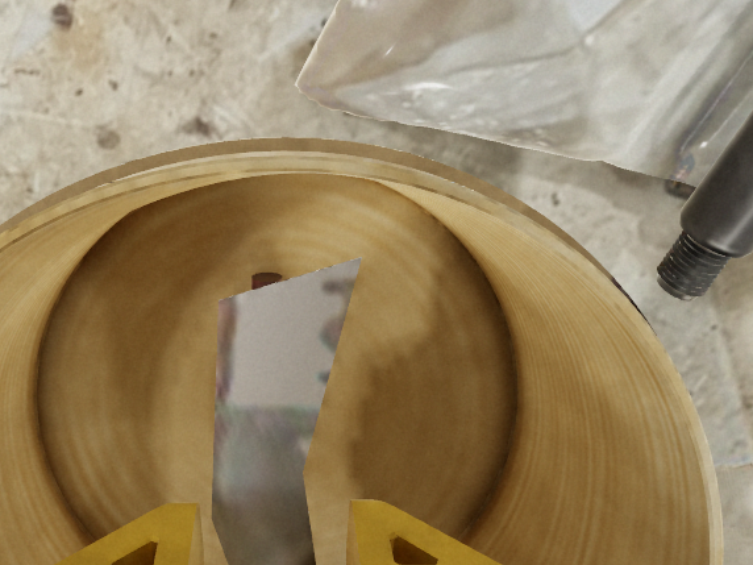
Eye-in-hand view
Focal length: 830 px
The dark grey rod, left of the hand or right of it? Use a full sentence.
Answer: Aligning the TCP with the dark grey rod requires a shift to the right.
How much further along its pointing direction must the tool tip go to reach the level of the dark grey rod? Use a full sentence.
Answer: The forward offset of the dark grey rod from the gripper's fingertips along the gripper's axis is 82 mm.
